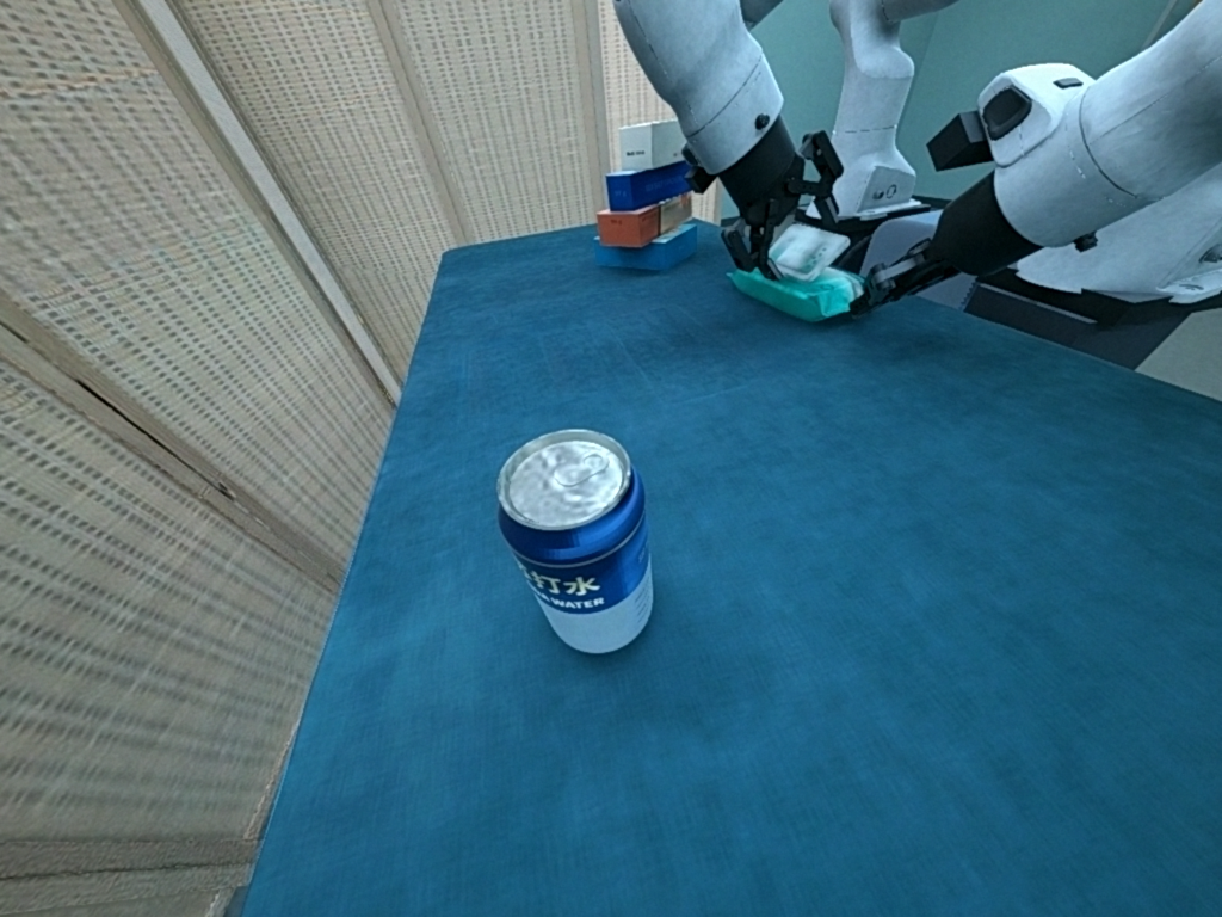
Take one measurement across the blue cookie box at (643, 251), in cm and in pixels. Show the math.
Actual span: about 21.3 cm
Endpoints: (595, 258), (696, 244)
Span in the image = sqrt((696 - 595)^2 + (258 - 244)^2) = 102 px
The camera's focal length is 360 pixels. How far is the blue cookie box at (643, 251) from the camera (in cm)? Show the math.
Depth = focal length * actual span / span in the image = 360 * 21.3 / 102 = 75.2 cm
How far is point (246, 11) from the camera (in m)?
0.90
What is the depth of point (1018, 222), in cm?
26.5
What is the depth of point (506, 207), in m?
1.28
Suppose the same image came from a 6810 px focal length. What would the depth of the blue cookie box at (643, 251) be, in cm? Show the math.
Depth = focal length * actual span / span in the image = 6810 * 21.3 / 102 = 1422.1 cm
